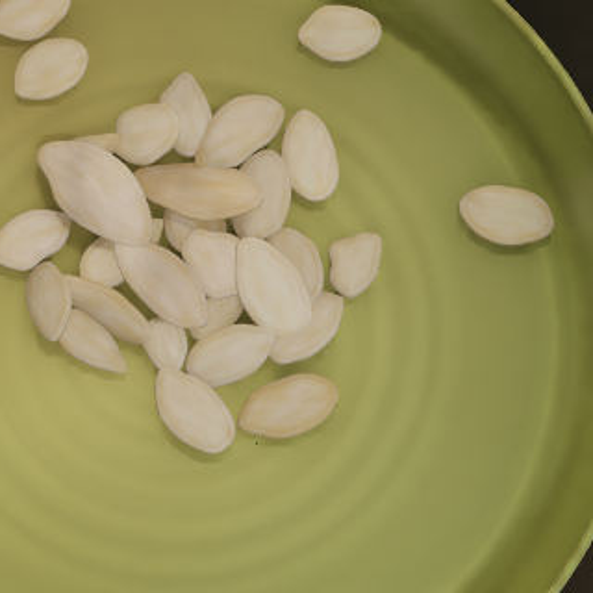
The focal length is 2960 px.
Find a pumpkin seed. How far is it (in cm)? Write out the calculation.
Position in the image: (314, 180)
Opposite edges: (294, 115), (324, 199)
Span in the image = √((324 - 294)² + (199 - 115)²) = 89 px
True span ≈ 1.9 cm
Depth = focal length · true span / span in the image = 2960 · 1.9 / 89 = 63.2 cm
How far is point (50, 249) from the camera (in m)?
0.60
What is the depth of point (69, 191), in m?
0.60
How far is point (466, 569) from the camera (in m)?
0.59
